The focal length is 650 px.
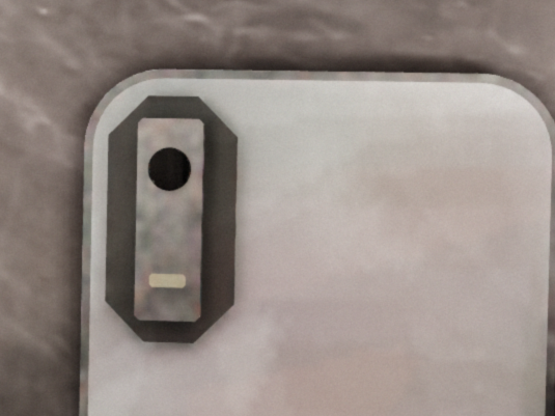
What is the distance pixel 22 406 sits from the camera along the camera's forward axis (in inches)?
4.22

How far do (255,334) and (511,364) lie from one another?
3.9cm

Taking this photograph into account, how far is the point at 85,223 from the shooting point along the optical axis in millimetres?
98

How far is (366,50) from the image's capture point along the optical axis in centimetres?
10.5

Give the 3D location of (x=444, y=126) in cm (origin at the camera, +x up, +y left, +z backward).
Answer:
(1.2, -2.5, -9.7)

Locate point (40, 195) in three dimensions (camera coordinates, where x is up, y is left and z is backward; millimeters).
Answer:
(2, 39, -107)

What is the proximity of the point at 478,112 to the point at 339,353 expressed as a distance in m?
0.042

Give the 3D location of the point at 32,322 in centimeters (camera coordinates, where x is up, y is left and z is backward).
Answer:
(-1.9, 4.1, -10.7)

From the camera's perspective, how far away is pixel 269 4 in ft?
0.346

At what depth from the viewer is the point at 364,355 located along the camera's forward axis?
0.098 meters

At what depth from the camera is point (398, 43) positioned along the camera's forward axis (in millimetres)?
105

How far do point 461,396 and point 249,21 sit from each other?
0.221ft

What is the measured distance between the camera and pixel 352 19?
10.5cm

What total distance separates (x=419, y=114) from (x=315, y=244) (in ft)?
0.082

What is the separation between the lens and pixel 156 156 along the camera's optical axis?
0.311 feet

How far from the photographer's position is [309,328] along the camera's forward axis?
3.86 inches

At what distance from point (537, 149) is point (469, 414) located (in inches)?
1.61
